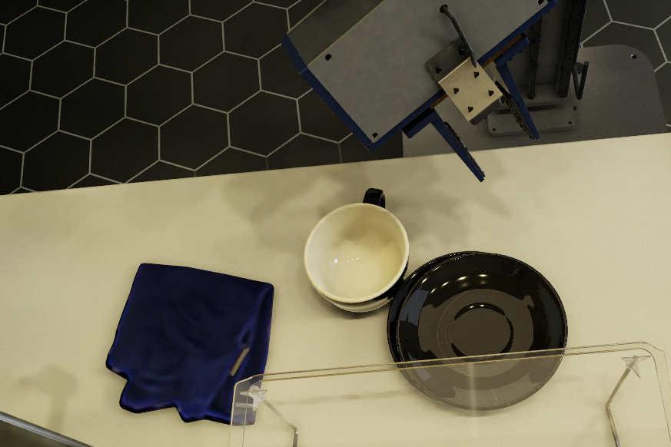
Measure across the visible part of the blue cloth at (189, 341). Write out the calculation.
True size ≈ 15.1 cm
Opposite edges: (176, 410), (203, 269)
Apparent size = √((203 - 176)² + (410 - 269)²) = 144 px
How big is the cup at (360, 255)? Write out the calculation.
True size ≈ 10.2 cm
Opposite edges: (312, 285), (404, 229)
Apparent size = √((404 - 312)² + (285 - 229)²) = 108 px
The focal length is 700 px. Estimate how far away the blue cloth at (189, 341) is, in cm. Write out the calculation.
Distance from the camera = focal length × true size / apparent size = 700 × 15.1 / 144 = 73.4 cm
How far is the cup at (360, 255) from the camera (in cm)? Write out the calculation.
Distance from the camera = focal length × true size / apparent size = 700 × 10.2 / 108 = 66.1 cm
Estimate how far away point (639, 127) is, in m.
1.359
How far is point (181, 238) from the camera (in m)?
0.766
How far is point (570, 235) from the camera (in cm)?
71.3
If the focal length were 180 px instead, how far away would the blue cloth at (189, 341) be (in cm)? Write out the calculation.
Distance from the camera = focal length × true size / apparent size = 180 × 15.1 / 144 = 18.9 cm
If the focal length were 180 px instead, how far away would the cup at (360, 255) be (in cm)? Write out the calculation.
Distance from the camera = focal length × true size / apparent size = 180 × 10.2 / 108 = 17.0 cm
